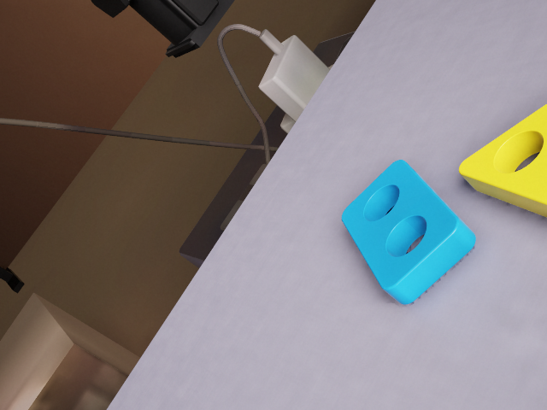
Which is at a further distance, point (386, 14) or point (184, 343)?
point (386, 14)

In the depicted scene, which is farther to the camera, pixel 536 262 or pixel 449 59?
pixel 449 59

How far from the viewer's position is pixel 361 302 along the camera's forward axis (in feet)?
0.587

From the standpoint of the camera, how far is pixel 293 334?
19.4cm

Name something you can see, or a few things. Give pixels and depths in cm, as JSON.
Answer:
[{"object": "blue rectangle", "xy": [416, 200], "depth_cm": 17.4}, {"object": "charger cable", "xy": [246, 98], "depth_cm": 53.3}]

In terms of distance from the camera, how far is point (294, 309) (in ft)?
0.660

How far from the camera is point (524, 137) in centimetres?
16.0

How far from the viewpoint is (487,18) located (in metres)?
0.223

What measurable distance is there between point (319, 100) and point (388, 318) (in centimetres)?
14.3

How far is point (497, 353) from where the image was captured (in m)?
0.135

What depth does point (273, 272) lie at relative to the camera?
22.5 cm

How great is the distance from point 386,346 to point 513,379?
0.124 feet

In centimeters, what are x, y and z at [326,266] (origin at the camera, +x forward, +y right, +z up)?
(20.3, 1.6, -1.9)

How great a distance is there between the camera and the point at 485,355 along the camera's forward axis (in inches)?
5.40

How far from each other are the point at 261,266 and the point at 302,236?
0.020m

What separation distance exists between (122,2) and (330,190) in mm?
374

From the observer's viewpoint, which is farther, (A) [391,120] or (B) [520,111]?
(A) [391,120]

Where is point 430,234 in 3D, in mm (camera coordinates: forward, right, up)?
(161, 39, -7)
